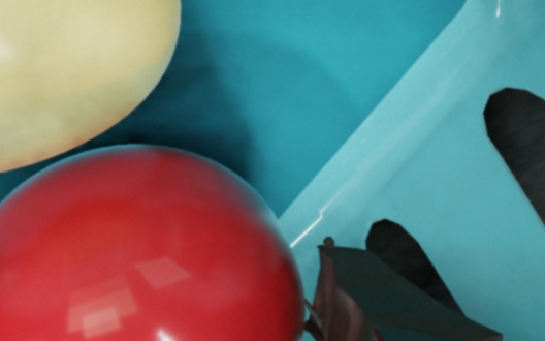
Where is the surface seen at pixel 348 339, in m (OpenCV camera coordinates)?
(0.010, 0.022, 0.176)

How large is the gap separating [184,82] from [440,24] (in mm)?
41

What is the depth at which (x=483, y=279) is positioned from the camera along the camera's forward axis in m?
0.200

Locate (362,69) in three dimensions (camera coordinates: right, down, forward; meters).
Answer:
(0.014, -0.016, 0.207)

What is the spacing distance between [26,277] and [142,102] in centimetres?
3.9

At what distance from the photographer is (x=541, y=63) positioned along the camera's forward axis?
0.660ft

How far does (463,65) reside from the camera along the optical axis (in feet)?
0.685

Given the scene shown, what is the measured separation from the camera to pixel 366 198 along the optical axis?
0.219m

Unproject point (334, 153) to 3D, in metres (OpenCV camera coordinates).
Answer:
(0.010, -0.003, 0.217)

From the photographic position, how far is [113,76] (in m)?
0.149

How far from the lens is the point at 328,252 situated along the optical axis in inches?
7.44

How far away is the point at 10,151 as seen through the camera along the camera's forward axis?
0.149 metres

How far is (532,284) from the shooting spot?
0.637 ft

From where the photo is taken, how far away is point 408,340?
0.163m
